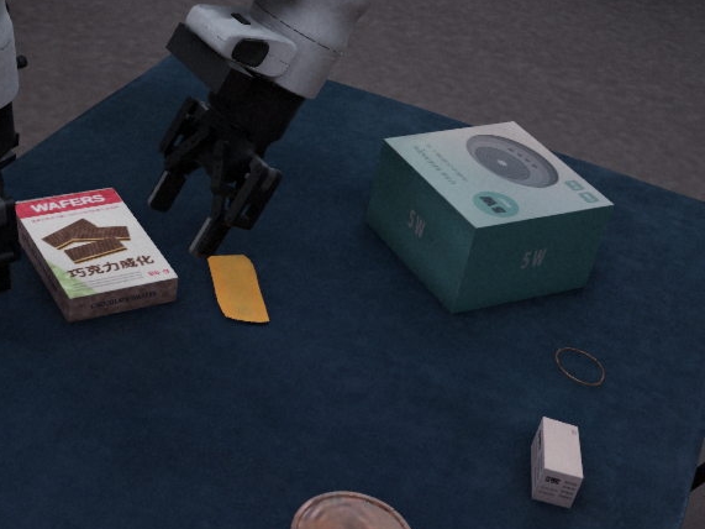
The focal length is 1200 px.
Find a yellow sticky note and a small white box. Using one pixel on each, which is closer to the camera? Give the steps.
Yellow sticky note: pixel (233, 293), depth ~ 108.5 cm
Small white box: pixel (561, 483), depth ~ 90.2 cm
Comparison: 90.2 < 108.5
Closer to the camera: small white box
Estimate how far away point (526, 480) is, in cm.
93.2
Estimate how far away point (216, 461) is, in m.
0.91
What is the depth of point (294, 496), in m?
0.89
